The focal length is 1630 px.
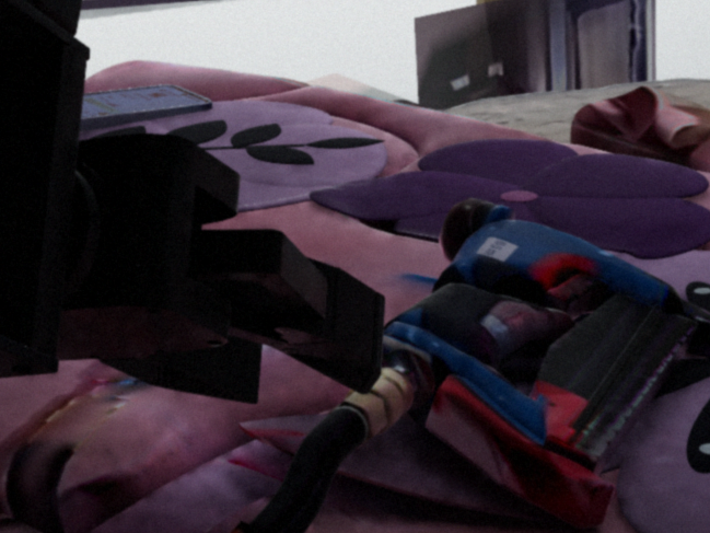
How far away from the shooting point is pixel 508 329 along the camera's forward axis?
2.444 ft

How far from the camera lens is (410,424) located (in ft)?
2.396

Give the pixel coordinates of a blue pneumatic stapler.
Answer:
(532,447)

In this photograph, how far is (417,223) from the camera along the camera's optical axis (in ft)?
3.309

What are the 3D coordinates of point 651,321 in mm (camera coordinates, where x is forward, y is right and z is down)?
(784, 143, 26)

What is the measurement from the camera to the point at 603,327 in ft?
2.517

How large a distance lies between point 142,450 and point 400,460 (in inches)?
4.36

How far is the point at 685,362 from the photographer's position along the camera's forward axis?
794 mm

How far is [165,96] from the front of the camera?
4.399 feet

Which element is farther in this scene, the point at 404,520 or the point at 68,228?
the point at 404,520

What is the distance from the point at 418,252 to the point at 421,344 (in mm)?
235

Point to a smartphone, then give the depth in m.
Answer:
[144,108], 1.299 m

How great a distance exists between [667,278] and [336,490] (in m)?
0.311

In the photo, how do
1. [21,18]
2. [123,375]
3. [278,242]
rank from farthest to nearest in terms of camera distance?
[123,375] → [278,242] → [21,18]

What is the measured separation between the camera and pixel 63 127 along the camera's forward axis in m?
0.461

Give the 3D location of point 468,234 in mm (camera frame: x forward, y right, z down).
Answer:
(832, 58, -16)

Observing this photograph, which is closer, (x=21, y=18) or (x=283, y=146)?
(x=21, y=18)

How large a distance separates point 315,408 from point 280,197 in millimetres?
364

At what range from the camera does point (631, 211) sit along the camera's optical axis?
3.318ft
